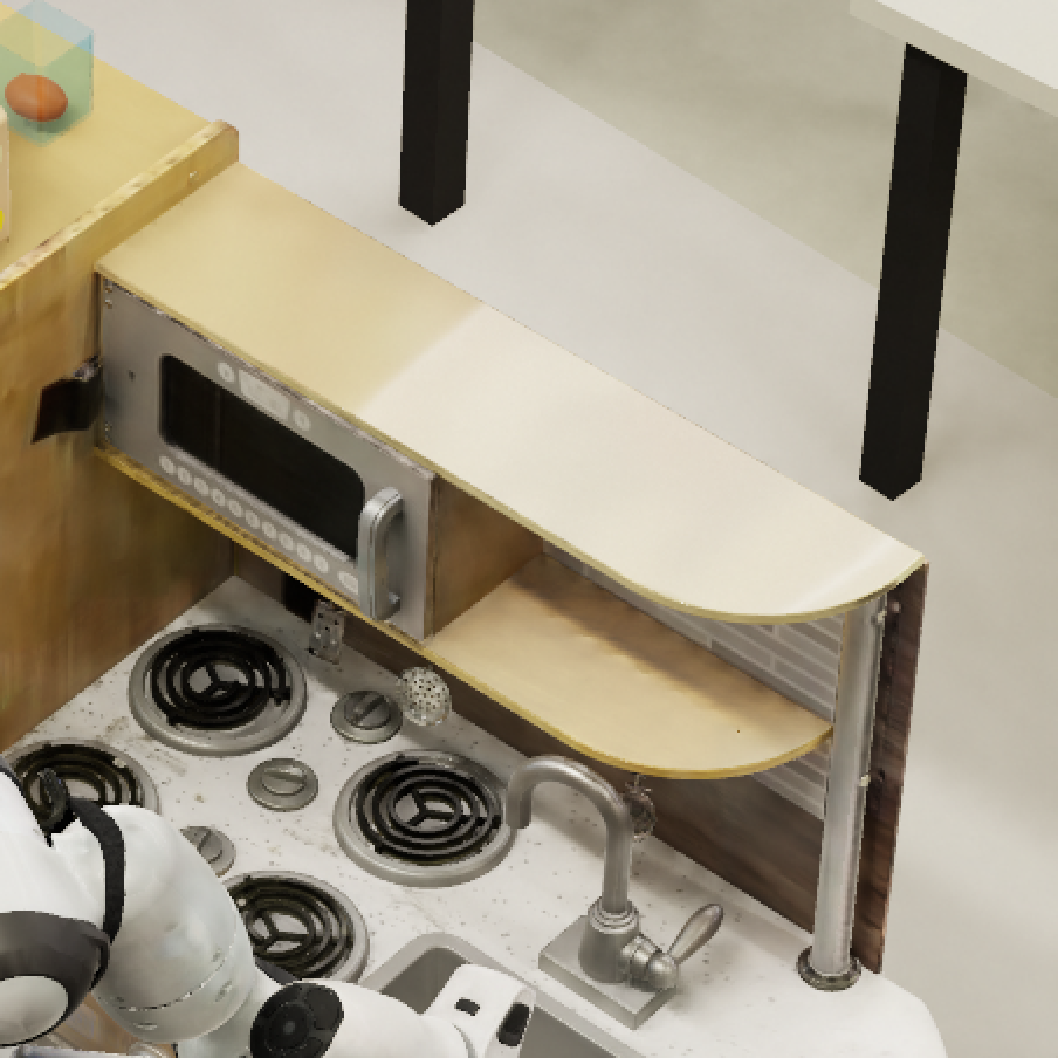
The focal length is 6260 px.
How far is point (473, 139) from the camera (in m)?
6.108
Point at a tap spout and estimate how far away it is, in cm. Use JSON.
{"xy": [609, 794], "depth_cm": 440.1}
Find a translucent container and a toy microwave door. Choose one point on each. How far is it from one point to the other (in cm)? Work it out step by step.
Translucent container: pixel (38, 83), depth ≈ 450.5 cm
Toy microwave door: pixel (155, 417), depth ≈ 452.9 cm
Offset in the image plane ≈ 25.6 cm
Depth offset = 452.9 - 450.5 = 2.4 cm
Distance = √(offset in the image plane² + depth offset²) = √(25.6² + 2.4²) = 25.7 cm
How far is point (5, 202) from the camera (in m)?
4.440
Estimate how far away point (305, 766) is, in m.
4.678
